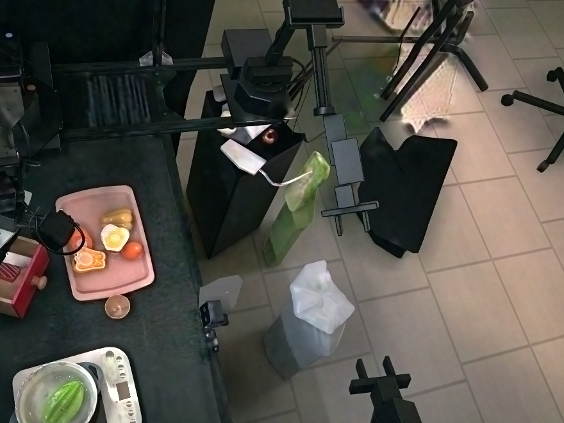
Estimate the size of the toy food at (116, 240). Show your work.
Real size ≈ 5.0 cm
Opposite edges: (100, 235), (126, 243)
Size in the image = √((126 - 100)² + (243 - 235)²) = 27 px
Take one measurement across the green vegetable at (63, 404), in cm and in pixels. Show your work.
Real size ≈ 4.6 cm
Opposite edges: (52, 395), (75, 414)
Size in the image = √((75 - 52)² + (414 - 395)²) = 30 px
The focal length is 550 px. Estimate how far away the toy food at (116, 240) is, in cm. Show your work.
Depth = focal length × real size / size in the image = 550 × 5.0 / 27 = 101.9 cm
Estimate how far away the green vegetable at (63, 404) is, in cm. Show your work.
Depth = focal length × real size / size in the image = 550 × 4.6 / 30 = 84.3 cm
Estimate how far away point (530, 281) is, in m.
2.196
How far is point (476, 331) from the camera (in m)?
2.035
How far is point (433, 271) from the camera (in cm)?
210.7
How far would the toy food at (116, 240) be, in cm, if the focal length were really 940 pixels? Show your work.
Depth = focal length × real size / size in the image = 940 × 5.0 / 27 = 174.1 cm
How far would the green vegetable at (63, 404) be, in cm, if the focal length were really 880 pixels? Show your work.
Depth = focal length × real size / size in the image = 880 × 4.6 / 30 = 134.9 cm
